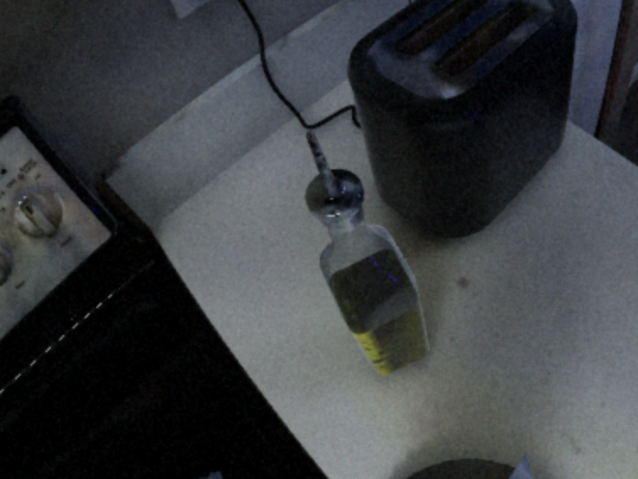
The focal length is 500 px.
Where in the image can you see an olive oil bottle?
(346, 261)

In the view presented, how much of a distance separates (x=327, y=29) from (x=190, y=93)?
0.639 ft

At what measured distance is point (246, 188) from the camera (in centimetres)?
63.4

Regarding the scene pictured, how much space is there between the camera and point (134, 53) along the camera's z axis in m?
0.508

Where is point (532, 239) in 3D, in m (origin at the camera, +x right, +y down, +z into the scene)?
(0.225, 0.002, 0.498)

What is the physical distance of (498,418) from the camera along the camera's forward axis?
0.420m

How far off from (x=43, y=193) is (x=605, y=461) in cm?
56.3

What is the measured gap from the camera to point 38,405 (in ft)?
1.797

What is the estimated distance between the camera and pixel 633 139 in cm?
152.7

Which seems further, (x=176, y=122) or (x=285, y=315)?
(x=176, y=122)

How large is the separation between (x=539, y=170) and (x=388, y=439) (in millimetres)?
332

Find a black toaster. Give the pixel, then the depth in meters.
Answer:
(440,109), 0.372 meters

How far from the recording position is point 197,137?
1.961 ft

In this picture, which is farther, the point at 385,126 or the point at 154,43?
the point at 154,43

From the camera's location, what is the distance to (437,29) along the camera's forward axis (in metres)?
0.448

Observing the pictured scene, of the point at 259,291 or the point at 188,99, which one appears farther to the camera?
the point at 188,99

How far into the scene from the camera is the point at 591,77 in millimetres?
1020

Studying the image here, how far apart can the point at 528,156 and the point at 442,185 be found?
11.8 cm

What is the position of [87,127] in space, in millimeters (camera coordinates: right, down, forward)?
(-269, -126, 529)
